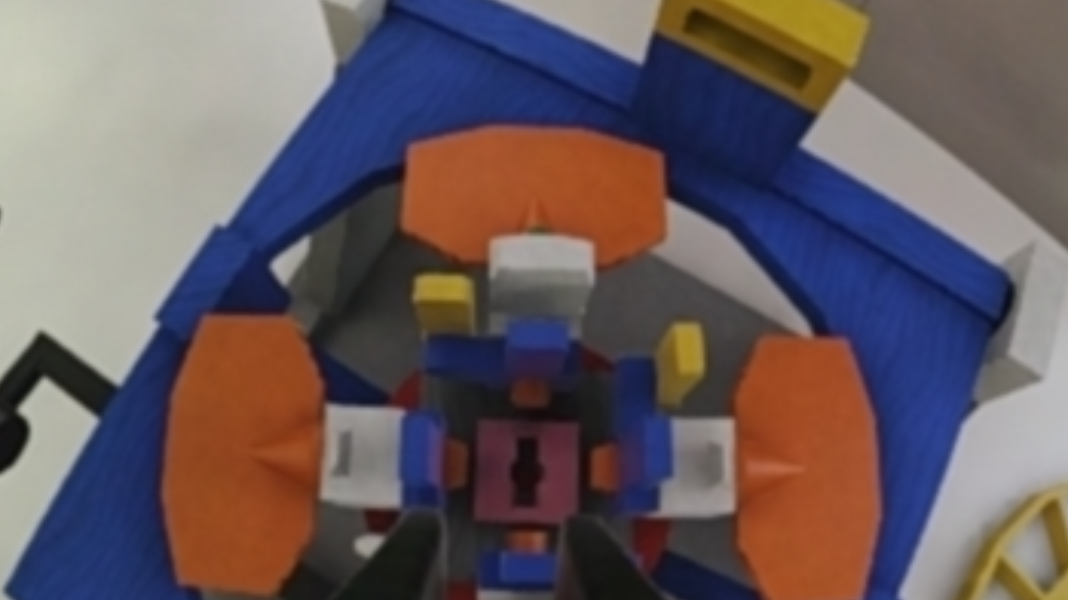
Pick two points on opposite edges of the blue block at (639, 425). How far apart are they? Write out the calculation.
Real size ≈ 4.0 cm
Endpoints: (639, 358), (639, 516)
Apparent size = 516 - 358 = 158 px
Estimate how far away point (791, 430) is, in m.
0.202
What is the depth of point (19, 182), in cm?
43.1
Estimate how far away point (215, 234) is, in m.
0.233
